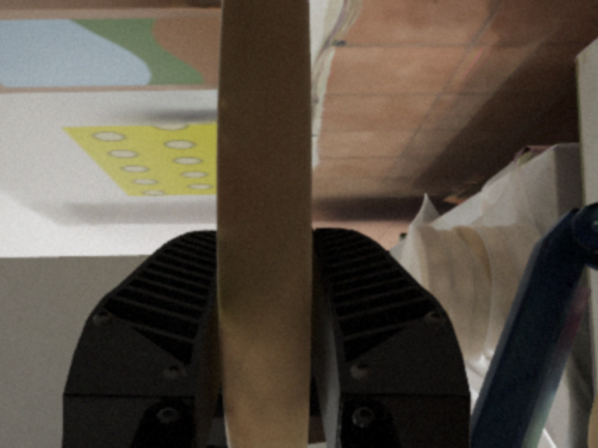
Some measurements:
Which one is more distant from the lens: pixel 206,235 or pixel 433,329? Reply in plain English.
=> In terms of distance to the camera, between pixel 206,235 and pixel 433,329 the larger belongs to pixel 206,235.
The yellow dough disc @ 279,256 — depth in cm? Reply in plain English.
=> Relative to the camera, the yellow dough disc @ 279,256 sits at a depth of 13.8 centimetres.
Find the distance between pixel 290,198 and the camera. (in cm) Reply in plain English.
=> Pixel 290,198 lies at roughly 13.9 centimetres from the camera.
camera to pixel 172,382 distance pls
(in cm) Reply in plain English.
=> The camera sees pixel 172,382 at a depth of 12.4 centimetres.
